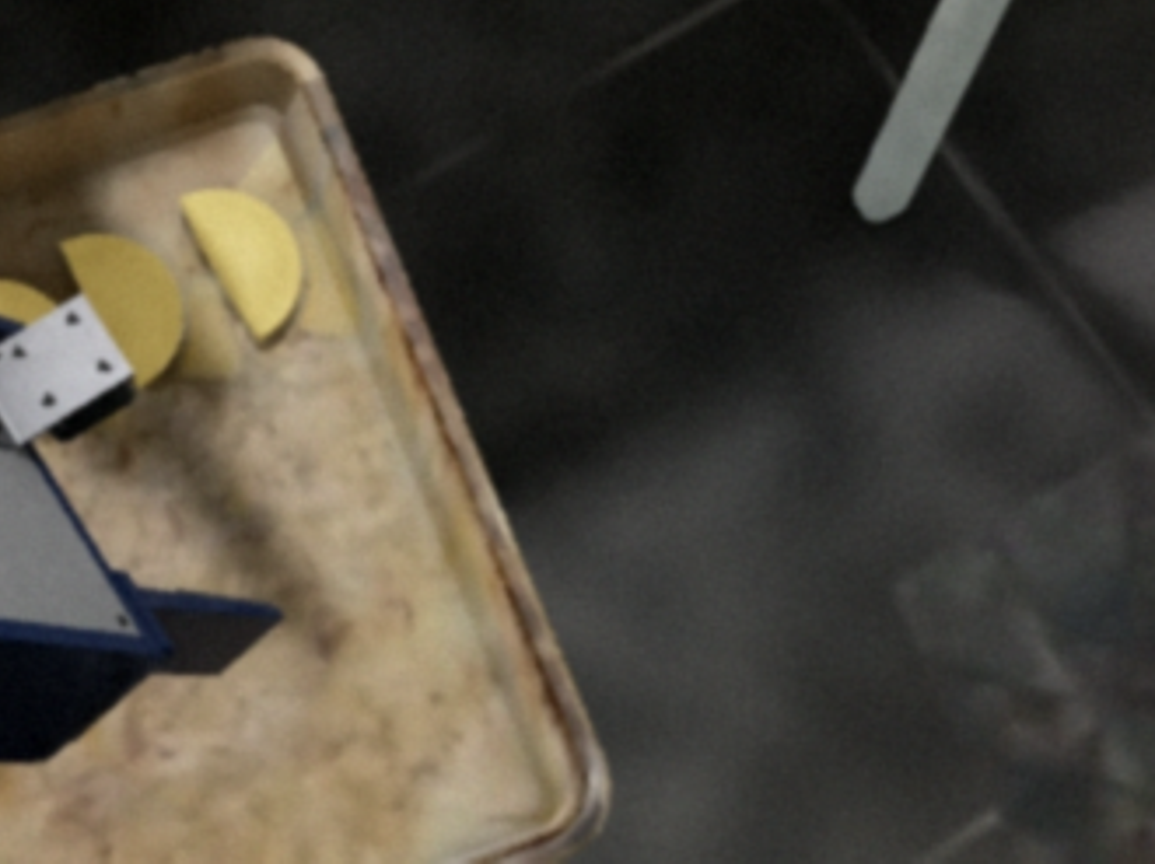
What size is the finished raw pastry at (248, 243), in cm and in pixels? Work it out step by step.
Physical span ~ 5.1 cm
Edge pixels: (218, 189), (287, 314)
Span in pixels = sqrt((287 - 218)**2 + (314 - 189)**2) = 143 px
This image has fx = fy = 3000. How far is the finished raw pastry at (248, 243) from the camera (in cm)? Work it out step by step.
Distance = focal length * physical span / span in pixels = 3000 * 5.1 / 143 = 107.0 cm
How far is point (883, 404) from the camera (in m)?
1.466
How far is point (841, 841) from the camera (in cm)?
138.4
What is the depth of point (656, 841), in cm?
138.5
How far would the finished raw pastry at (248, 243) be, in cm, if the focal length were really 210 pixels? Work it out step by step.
Distance = focal length * physical span / span in pixels = 210 * 5.1 / 143 = 7.5 cm
